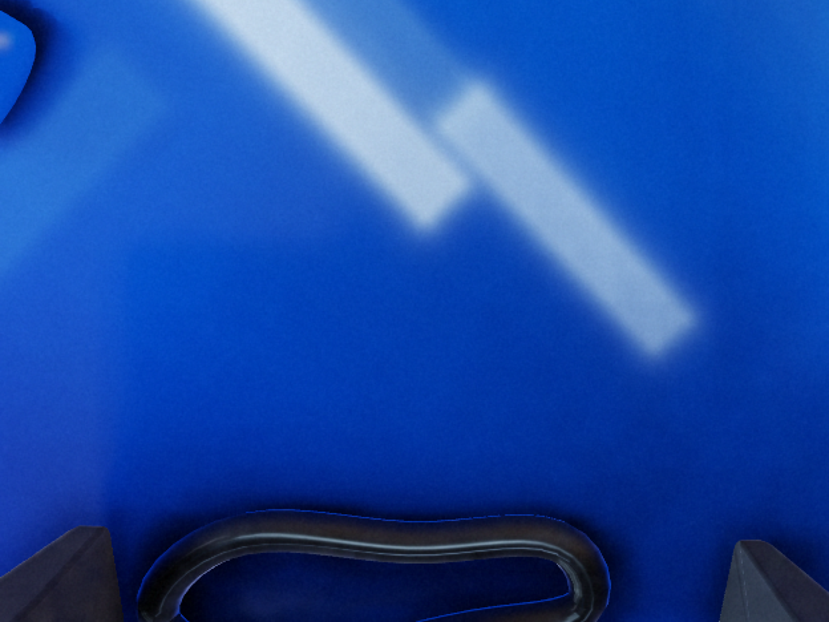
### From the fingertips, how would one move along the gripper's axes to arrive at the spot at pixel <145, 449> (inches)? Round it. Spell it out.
Left one inch, up zero inches, forward zero inches.

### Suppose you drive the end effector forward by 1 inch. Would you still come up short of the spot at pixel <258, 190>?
Nope.

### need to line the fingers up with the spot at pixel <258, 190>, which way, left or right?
Left.

